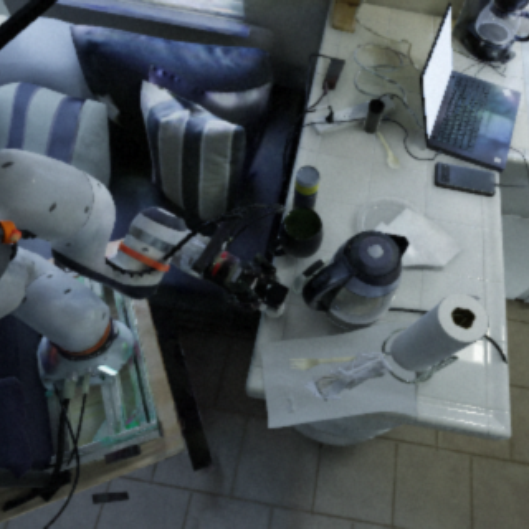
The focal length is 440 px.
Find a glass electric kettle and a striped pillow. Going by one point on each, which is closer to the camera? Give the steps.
Glass electric kettle: at (367, 273), depth: about 80.2 cm
Striped pillow: at (205, 179), depth: about 148.5 cm
Comparison: 80.2 < 148.5
Closer: glass electric kettle
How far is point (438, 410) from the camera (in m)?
0.94
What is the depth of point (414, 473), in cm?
173.8
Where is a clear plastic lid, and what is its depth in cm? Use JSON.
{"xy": [386, 207], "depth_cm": 116.0}
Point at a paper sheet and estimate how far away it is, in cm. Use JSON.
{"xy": [298, 407], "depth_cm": 91.1}
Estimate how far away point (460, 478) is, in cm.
174.3
